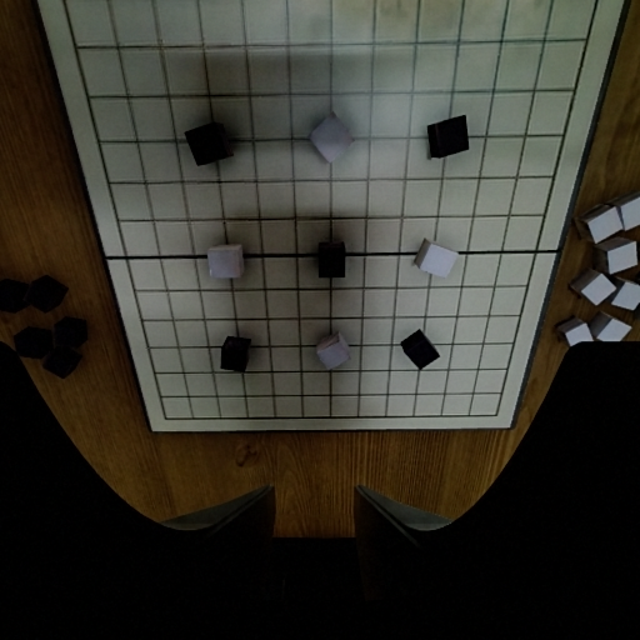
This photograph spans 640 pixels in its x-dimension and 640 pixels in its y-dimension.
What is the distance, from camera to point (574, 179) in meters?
0.14

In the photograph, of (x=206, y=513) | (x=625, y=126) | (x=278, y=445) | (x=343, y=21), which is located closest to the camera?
(x=206, y=513)

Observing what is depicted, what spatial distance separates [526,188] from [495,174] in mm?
14

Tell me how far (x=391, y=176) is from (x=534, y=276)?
75 mm

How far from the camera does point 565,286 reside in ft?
0.57

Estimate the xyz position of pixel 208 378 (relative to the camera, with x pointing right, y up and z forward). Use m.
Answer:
(-0.054, -0.028, 0.177)

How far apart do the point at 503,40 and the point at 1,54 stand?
0.18m

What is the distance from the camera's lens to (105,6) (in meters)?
0.12

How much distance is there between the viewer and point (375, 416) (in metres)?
0.19

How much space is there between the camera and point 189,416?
0.19 m

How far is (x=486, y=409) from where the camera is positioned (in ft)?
0.61

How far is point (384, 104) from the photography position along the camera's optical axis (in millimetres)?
129

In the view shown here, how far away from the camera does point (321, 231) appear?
0.15 metres

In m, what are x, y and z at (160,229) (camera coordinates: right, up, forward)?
(-0.063, 0.036, 0.147)

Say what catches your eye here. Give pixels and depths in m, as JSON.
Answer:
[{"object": "small cube", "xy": [335, 136], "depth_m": 0.124}, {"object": "black cube", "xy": [48, 291], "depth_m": 0.164}]

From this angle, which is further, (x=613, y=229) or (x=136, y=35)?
(x=613, y=229)

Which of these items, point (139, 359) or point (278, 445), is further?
point (278, 445)

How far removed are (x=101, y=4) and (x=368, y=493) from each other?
0.17m
